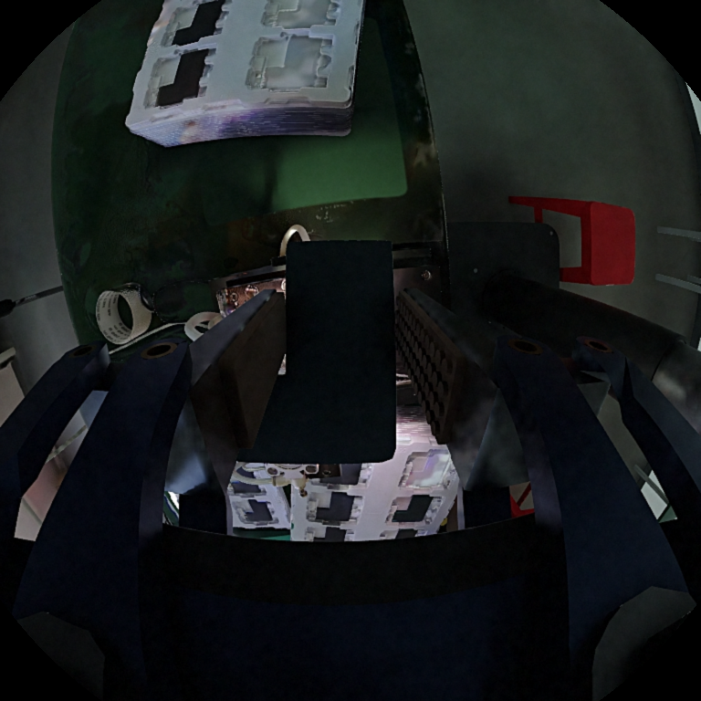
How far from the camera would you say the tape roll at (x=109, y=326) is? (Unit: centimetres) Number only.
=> 37.6
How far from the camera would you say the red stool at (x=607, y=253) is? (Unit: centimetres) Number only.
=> 69.0
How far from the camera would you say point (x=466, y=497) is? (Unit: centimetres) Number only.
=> 4.6
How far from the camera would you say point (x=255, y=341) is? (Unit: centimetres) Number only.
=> 6.1
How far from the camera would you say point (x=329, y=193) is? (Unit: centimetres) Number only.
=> 36.2
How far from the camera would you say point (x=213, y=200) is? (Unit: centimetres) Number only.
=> 35.4
